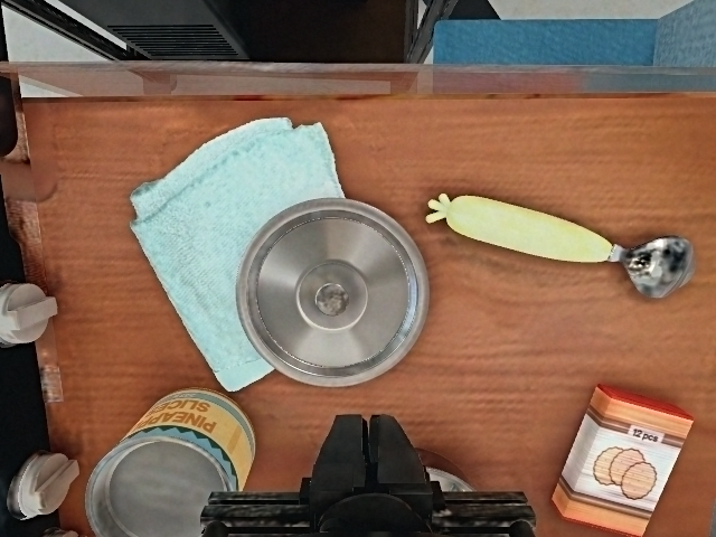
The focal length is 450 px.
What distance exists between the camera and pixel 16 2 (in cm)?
46.0

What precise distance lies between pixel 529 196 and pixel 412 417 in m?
0.137

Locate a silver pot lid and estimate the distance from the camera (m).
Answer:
(326, 272), 0.232 m

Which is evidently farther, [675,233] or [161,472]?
[675,233]

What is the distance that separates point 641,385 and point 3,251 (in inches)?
13.60

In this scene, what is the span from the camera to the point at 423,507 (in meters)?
0.131

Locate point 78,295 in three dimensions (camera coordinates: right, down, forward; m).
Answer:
(-0.150, 0.015, 0.244)

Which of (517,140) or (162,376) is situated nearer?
(517,140)

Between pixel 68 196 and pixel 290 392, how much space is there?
156 millimetres

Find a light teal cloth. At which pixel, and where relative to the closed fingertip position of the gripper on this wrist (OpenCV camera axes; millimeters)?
[247,172], offset (-59, -116, 46)

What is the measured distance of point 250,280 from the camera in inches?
9.21

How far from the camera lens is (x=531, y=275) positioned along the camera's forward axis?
0.800 ft

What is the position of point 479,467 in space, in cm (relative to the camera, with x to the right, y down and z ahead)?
(7.0, 11.5, 26.3)

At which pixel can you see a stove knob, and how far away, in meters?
(40, 489), 0.232 meters

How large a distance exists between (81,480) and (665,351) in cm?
34.0

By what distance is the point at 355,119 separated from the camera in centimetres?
22.9

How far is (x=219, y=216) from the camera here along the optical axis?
0.232 metres

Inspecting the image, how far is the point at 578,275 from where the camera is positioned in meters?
0.244

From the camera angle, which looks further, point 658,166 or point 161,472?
point 658,166

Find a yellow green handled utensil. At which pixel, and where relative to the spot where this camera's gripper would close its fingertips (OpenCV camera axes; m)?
(484,220), offset (0.057, -0.091, 0.035)

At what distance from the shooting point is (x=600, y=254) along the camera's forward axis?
8.95 inches
